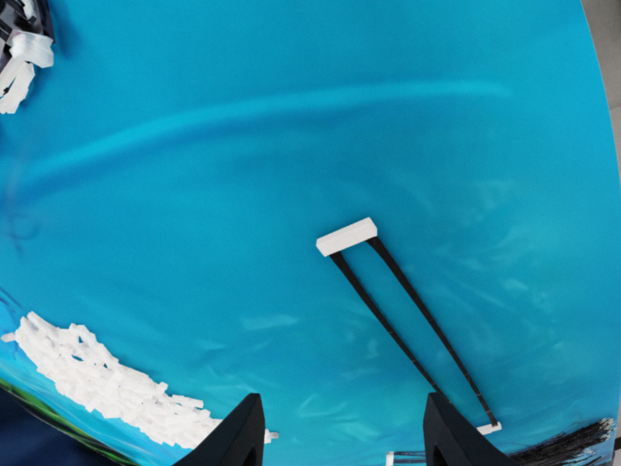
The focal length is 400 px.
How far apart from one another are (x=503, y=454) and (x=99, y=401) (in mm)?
382

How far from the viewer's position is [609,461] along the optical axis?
402 mm

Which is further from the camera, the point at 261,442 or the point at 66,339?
the point at 66,339

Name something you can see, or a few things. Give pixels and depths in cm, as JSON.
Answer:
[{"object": "black cable harness", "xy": [340, 263], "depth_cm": 20.3}]

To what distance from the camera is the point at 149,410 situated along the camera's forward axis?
32.4 centimetres

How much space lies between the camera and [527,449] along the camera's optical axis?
1.165ft

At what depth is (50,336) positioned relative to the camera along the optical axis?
0.940ft

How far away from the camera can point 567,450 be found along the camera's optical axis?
34.6 centimetres

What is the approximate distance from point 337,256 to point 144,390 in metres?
0.21

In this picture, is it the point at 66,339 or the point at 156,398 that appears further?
the point at 156,398

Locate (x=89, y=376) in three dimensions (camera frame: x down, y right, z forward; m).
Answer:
(0.121, -0.194, 0.299)

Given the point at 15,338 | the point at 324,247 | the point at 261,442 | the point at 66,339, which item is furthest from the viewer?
the point at 15,338

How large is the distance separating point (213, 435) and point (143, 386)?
0.26 meters

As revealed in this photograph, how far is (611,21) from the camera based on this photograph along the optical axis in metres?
0.50

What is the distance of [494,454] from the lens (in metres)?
0.07

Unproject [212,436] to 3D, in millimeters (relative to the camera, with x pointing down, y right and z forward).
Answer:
(44, -22, 79)

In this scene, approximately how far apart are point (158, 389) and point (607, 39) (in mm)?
850

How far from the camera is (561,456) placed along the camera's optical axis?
356mm
